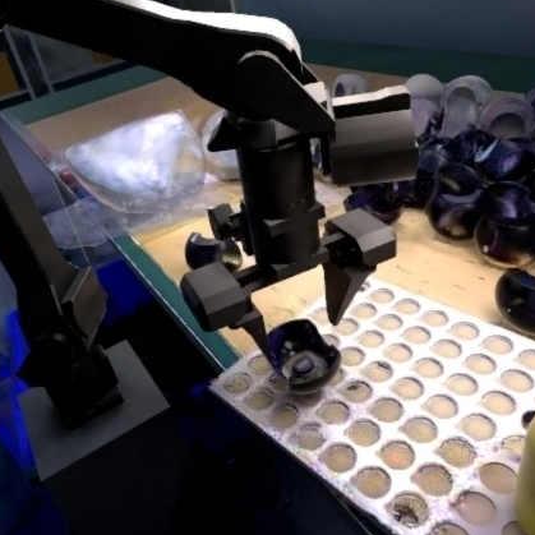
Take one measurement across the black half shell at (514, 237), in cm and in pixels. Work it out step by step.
Actual size ~ 5.9 cm
Opposite edges: (514, 217), (514, 268)
Size in the image = 268 - 217 = 51 px
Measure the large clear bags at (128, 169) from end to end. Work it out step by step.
Actual size ~ 23.5 cm
Opposite edges: (83, 187), (200, 141)
Size in the image = sqrt((200 - 83)**2 + (187 - 141)**2) = 126 px
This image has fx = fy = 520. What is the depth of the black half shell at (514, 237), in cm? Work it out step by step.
Distance = focal length * actual size / size in the image = 520 * 5.9 / 51 = 60.2 cm
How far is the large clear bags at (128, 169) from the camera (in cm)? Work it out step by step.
Distance = focal length * actual size / size in the image = 520 * 23.5 / 126 = 97.0 cm
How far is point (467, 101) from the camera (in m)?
0.878
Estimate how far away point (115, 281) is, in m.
1.220
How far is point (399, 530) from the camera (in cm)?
38.4
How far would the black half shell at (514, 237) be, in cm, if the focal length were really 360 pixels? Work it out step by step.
Distance = focal length * actual size / size in the image = 360 * 5.9 / 51 = 41.6 cm
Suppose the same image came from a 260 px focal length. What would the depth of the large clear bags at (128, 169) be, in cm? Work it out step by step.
Distance = focal length * actual size / size in the image = 260 * 23.5 / 126 = 48.5 cm
